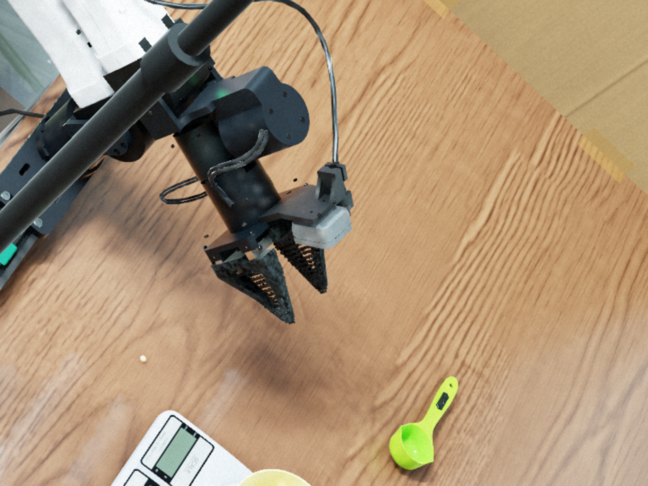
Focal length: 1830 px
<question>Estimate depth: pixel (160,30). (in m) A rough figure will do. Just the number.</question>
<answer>1.6</answer>
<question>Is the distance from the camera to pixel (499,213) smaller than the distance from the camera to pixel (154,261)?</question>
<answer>no</answer>
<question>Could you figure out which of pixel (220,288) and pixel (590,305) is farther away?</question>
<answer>pixel (590,305)</answer>
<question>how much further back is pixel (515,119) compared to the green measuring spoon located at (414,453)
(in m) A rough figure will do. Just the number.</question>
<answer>0.3</answer>
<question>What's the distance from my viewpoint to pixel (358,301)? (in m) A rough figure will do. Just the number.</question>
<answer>2.0</answer>
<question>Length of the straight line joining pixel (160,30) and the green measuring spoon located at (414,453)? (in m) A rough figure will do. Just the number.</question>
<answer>0.6</answer>
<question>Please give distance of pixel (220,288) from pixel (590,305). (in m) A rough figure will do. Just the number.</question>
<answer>0.5</answer>
